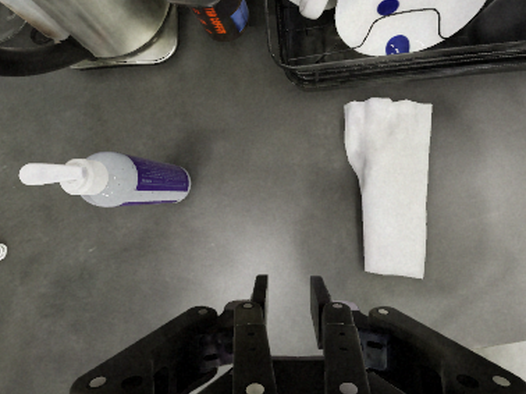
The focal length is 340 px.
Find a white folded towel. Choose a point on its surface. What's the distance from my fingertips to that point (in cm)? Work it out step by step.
Where the fingertips would meet: at (289, 295), depth: about 19.2 cm
White folded towel: at (391, 223), depth: about 38.0 cm
Ahead = object depth - fingertip depth = 38.0 - 19.2 = 18.8 cm
Right of the fingertips: about 12.1 cm
Down from the fingertips: about -0.4 cm
Straight-line distance = sqrt(ahead^2 + right^2 + down^2) = sqrt(18.8^2 + 12.1^2 + (-0.4)^2) = 22.4 cm
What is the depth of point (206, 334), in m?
0.136
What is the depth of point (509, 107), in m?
0.390
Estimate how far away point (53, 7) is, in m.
0.326
